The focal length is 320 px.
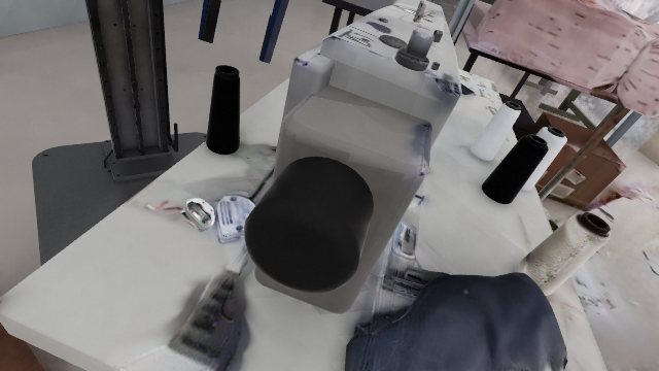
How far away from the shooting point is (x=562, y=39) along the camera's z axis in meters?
1.262

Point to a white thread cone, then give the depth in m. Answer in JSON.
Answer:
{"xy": [561, 259], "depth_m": 0.369}

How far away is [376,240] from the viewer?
242 mm

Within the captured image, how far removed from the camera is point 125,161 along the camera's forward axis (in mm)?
969

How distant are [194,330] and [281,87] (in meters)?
0.513

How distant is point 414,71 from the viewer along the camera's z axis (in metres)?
0.252

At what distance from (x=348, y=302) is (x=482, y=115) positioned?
0.730 m

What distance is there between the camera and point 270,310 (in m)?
0.299

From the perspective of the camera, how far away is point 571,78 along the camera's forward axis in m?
1.295

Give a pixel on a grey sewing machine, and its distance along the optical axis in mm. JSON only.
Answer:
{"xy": [339, 193], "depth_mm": 187}

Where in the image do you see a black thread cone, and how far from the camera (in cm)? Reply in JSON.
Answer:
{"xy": [229, 109], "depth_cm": 41.4}

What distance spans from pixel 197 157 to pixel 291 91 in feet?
0.776

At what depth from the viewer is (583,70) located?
126.4cm

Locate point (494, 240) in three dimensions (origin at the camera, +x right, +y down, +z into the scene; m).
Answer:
(0.236, 0.079, 0.463)

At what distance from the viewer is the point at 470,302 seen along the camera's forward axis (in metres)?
0.296

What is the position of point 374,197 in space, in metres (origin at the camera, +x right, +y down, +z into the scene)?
(0.030, 0.008, 0.219)

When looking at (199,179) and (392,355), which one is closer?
(392,355)

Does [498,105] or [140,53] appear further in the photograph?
[498,105]

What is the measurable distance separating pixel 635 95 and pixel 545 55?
0.350 metres
